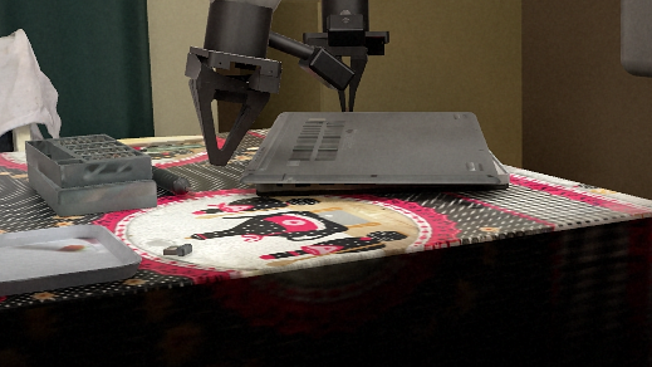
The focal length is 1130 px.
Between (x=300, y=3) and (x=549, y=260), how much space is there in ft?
6.692

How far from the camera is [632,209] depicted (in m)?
0.953

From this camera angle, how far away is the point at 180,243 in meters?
0.882

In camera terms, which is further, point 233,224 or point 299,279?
point 233,224

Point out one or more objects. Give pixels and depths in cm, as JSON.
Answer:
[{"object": "dark grey bit tray", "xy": [135, 166], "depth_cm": 101.5}, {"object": "dark grey screwdriver", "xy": [163, 179], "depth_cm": 109.0}, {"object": "light grey flat tray", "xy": [21, 258], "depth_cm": 83.9}]

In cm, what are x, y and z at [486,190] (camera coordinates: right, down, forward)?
(14.8, 0.6, 104.8)

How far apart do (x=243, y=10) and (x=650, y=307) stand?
0.428 m

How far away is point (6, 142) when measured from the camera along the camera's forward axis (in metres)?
1.513

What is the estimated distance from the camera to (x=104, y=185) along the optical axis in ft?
3.284

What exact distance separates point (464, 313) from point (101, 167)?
349 mm

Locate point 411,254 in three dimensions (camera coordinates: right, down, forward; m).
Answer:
(0.064, 0.053, 0.847)

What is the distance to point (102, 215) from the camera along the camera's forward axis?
3.265ft

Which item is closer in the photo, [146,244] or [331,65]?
[146,244]

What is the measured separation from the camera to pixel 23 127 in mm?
1511

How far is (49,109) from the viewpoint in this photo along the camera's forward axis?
5.073ft

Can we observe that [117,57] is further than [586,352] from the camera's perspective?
Yes

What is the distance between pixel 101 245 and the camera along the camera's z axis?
0.871m

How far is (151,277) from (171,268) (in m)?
0.025
